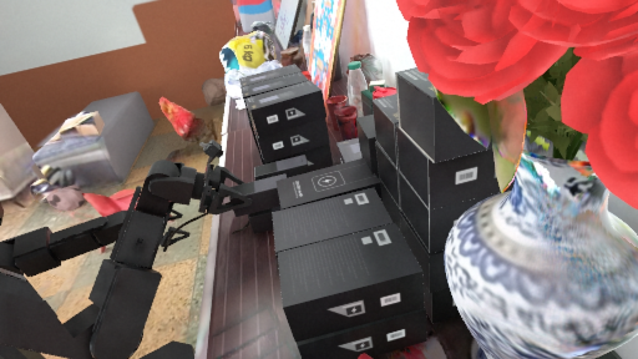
The distance from the camera to the spot at (20, 284) is 22.2 in.
Relative to the camera, the spot at (232, 72) is deeper than the spot at (292, 229) by 42.3 in.
The spot at (72, 231) sits deeper in the scene than the spot at (405, 81), by 23.5 in.
